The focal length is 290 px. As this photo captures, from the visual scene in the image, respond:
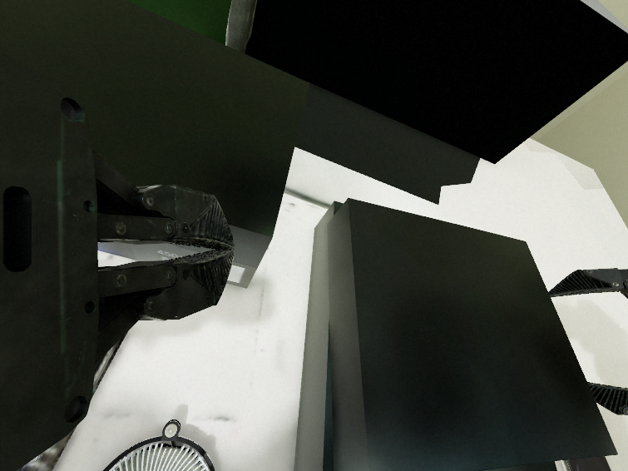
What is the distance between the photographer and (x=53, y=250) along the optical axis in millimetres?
62

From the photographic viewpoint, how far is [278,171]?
28.0cm

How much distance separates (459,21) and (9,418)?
660 millimetres

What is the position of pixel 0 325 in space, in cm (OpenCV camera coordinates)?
(-5.7, 1.6, 5.2)

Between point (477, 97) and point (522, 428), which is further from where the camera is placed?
point (477, 97)

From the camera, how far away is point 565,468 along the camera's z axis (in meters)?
0.38

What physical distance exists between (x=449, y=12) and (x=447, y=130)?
23.9 centimetres

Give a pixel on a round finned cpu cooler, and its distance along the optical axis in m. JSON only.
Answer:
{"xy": [170, 433], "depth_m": 0.218}

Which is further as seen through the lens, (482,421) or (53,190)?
(482,421)

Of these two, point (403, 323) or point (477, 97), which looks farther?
point (477, 97)

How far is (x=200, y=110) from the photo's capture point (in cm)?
28.1

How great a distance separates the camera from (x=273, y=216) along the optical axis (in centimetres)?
25.2

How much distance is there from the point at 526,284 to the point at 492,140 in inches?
18.34

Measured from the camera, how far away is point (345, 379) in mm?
236

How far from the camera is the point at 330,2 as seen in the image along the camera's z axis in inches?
19.01

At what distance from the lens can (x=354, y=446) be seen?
207mm

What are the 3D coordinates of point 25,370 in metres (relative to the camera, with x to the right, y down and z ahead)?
(-0.056, 0.026, 0.056)

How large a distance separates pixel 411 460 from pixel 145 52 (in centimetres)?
42.9
